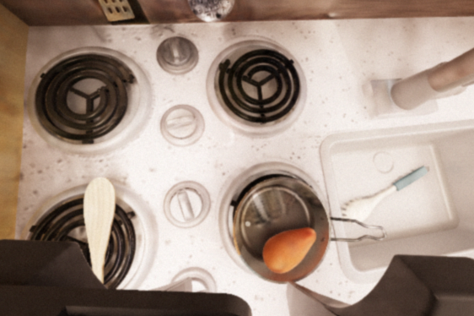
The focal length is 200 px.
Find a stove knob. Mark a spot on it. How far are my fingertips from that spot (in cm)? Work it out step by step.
Where the fingertips would meet: pixel (239, 284), depth ~ 13.8 cm
Stove knob: pixel (170, 53), depth ~ 25.7 cm
Forward = object depth - fingertip depth = 25.7 - 13.8 = 11.9 cm
Right of the fingertips ~ -9.2 cm
Down from the fingertips ~ -21.0 cm
Distance = sqrt(forward**2 + right**2 + down**2) = sqrt(11.9**2 + (-9.2)**2 + (-21.0)**2) = 25.8 cm
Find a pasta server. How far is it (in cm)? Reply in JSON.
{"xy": [356, 209], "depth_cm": 30.9}
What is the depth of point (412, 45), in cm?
31.5
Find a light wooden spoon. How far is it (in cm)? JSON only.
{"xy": [100, 191], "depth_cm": 21.2}
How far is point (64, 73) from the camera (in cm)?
23.2
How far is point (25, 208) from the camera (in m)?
0.221
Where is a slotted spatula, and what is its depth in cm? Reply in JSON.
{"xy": [126, 15], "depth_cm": 23.1}
